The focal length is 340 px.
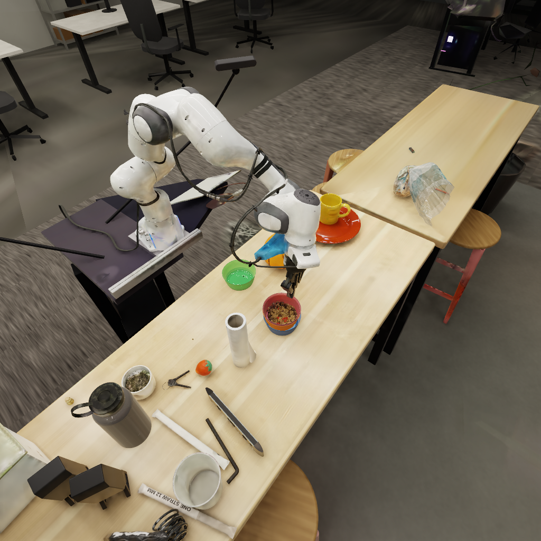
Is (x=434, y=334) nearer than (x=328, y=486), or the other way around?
(x=328, y=486)

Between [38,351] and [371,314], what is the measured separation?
6.844ft

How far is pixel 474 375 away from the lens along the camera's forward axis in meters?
1.982

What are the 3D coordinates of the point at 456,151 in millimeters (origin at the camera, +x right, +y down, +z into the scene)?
(960, -613, 1778)

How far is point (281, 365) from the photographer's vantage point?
40.07 inches

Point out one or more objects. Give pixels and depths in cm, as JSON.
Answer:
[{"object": "white tub", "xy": [198, 490], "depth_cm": 80.9}, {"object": "long dark block", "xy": [252, 439], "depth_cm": 84.4}, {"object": "stool", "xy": [472, 230], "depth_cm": 185.7}, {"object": "green bowl", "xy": [235, 269], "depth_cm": 126.5}, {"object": "dark water bottle", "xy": [137, 429], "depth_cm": 83.3}, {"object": "pink bowl", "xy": [279, 295], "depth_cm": 110.4}]

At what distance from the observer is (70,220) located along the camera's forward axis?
1592 millimetres

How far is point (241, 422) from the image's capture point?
0.871 m

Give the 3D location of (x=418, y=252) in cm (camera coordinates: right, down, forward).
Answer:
(56.7, -6.8, 131.5)

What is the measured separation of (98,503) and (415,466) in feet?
4.879

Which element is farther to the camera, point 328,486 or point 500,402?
point 500,402

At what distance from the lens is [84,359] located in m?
2.108

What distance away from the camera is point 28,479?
0.686 meters

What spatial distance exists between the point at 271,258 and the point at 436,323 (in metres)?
1.503

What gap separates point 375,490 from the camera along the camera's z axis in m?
1.631

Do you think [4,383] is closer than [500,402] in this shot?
No

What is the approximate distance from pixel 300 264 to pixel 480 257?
54.15 inches

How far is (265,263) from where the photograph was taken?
1.296 metres
